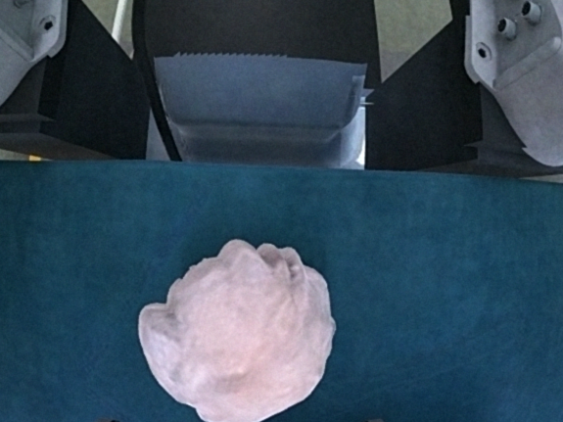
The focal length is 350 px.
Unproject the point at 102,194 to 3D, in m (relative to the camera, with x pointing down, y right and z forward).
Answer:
(-0.011, -0.131, 0.236)

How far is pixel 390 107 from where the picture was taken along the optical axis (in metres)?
0.462

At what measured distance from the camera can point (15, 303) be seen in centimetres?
23.1

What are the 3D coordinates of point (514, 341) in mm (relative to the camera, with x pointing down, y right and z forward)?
(124, 223, 273)

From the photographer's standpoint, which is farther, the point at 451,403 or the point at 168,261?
the point at 451,403

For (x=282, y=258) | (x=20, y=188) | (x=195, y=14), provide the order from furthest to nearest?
(x=195, y=14) → (x=20, y=188) → (x=282, y=258)

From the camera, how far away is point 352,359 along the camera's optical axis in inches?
10.13

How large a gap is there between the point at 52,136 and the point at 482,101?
1.155 ft

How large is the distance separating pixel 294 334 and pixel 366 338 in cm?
10.8

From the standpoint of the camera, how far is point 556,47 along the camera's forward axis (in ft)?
0.527

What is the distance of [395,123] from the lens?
44.6cm

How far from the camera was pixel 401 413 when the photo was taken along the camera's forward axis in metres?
0.264

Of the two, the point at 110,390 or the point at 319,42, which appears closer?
the point at 110,390

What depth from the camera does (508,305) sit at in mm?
270

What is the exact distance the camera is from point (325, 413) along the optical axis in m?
0.257

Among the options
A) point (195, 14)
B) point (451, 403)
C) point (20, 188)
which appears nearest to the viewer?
point (20, 188)

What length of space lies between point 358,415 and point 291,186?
0.198m

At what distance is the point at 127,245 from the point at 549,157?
1.124ft

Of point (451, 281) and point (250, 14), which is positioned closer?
point (451, 281)

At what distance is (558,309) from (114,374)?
41.8 cm

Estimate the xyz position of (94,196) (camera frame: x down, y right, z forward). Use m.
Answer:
(-0.010, -0.138, 0.236)

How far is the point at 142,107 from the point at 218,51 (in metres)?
0.369

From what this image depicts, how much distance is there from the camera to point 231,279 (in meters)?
0.175
